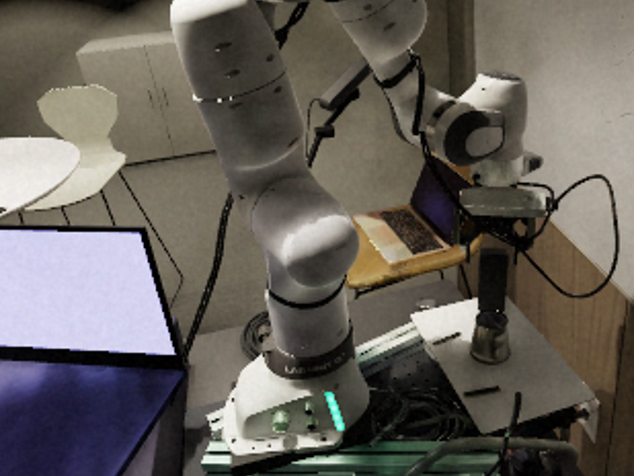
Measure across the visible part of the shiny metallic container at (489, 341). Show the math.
Actual size ≈ 8.9 cm
Edges: (489, 310), (489, 364)
Size in pixels = 364 − 310 = 54 px
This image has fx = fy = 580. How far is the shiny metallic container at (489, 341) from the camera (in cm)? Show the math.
Depth = focal length × actual size ÷ size in pixels = 580 × 8.9 ÷ 54 = 95.6 cm
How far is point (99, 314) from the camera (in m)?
0.862
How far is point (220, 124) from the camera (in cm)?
63.8
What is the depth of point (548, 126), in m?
1.504
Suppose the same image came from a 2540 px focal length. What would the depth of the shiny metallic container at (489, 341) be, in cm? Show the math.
Depth = focal length × actual size ÷ size in pixels = 2540 × 8.9 ÷ 54 = 418.6 cm
